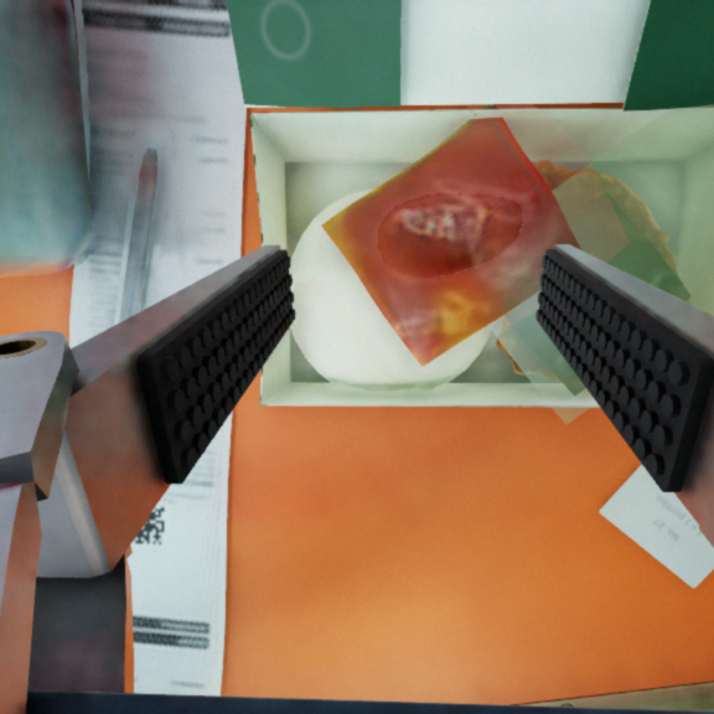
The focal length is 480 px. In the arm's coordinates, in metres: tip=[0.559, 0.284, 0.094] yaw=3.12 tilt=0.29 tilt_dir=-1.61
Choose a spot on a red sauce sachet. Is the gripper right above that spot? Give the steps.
Red sauce sachet: pixel (453, 244)
Where the gripper would land: (412, 285)
Gap right in the picture ≈ 0.014 m
Gap up in the picture ≈ 0.014 m
Picture right, in the arm's axes = (cos(yaw), sin(yaw)) = (cos(3.12), sin(3.12)) = (-1.000, 0.022)
Picture up, in the arm's axes = (-sin(yaw), cos(yaw)) = (-0.022, -1.000)
Move = gap right * picture right + gap up * picture up = 0.014 * (-1.000, 0.022) + 0.014 * (-0.022, -1.000) = (-0.014, -0.014) m
Goal = tip + move = (0.559, 0.284) + (-0.014, -0.014) = (0.545, 0.270) m
Distance to move = sqrt((-0.014)^2 + (-0.014)^2) = 0.01980 m
Lined up (within 0.02 m)? 0.01980 < 0.02, so yes
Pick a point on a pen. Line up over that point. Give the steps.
Pen: pixel (130, 285)
Where the gripper would land: (412, 285)
Gap right in the picture ≈ -0.127 m
Gap up in the picture ≈ 0.000 m
Picture right, in the arm's axes = (cos(yaw), sin(yaw)) = (cos(3.12), sin(3.12)) = (-1.000, 0.022)
Picture up, in the arm's axes = (-sin(yaw), cos(yaw)) = (-0.022, -1.000)
Move = gap right * picture right + gap up * picture up = -0.127 * (-1.000, 0.022) + 0.000 * (-0.022, -1.000) = (0.127, -0.003) m
Goal = tip + move = (0.559, 0.284) + (0.127, -0.003) = (0.686, 0.281) m
Distance to move = sqrt(0.127^2 + (-0.003)^2) = 0.127 m
Lined up to begin with (within 0.02 m)? 0.127 >= 0.02, so no
